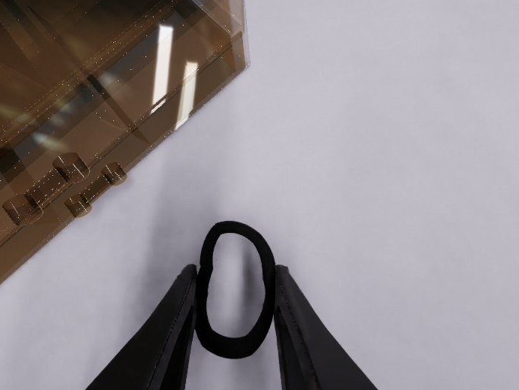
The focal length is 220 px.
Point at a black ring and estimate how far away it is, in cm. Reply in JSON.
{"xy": [204, 327], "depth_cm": 8.9}
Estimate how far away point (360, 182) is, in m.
0.13
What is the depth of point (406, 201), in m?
0.13
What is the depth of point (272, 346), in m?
0.12
